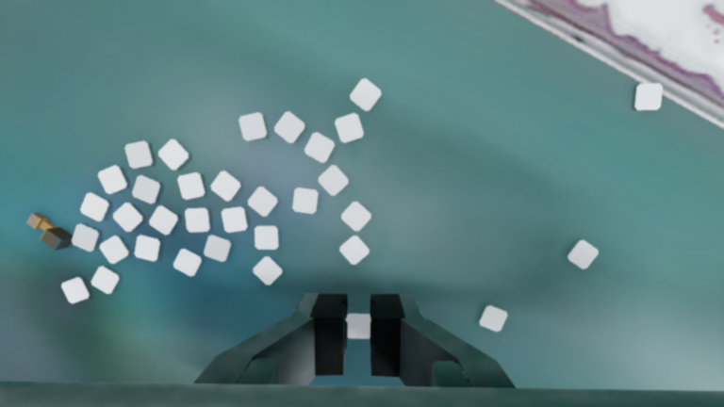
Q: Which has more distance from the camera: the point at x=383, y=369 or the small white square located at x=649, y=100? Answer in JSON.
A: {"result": "small white square located at x=649, y=100"}
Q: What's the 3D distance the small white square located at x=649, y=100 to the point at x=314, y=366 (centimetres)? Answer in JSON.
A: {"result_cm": 14.8}
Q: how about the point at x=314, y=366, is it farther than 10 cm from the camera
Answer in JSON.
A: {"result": false}
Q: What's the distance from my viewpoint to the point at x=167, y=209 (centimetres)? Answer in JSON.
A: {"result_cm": 9.6}
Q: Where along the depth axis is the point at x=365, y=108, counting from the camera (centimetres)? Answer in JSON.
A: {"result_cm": 9.1}
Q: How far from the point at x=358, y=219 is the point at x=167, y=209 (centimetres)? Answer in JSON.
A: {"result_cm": 7.6}
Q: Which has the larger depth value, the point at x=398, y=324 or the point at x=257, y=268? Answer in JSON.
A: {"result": "point at x=257, y=268"}
